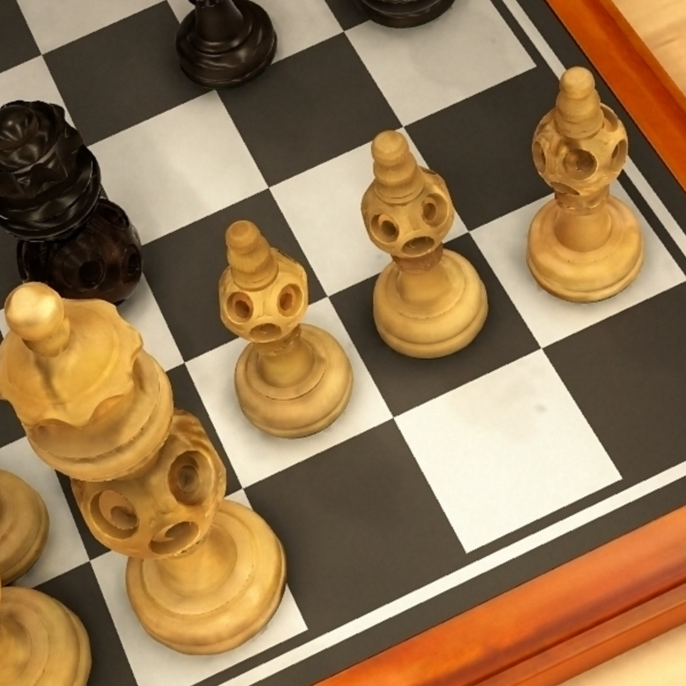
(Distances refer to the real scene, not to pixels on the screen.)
The spot at pixel (124, 341) to the spot at pixel (348, 457), how far? -> Approximately 11.1 cm
The spot at pixel (543, 437) to the spot at pixel (582, 290), how far? -> Approximately 3.8 cm
The spot at pixel (167, 132) to the spot at pixel (360, 346), how far? -> Approximately 9.1 cm
How far does the spot at pixel (124, 341) lie from the point of view of this shot? -> Approximately 28.9 cm
What is the depth value of the spot at pixel (348, 457)? -> Approximately 38.9 cm
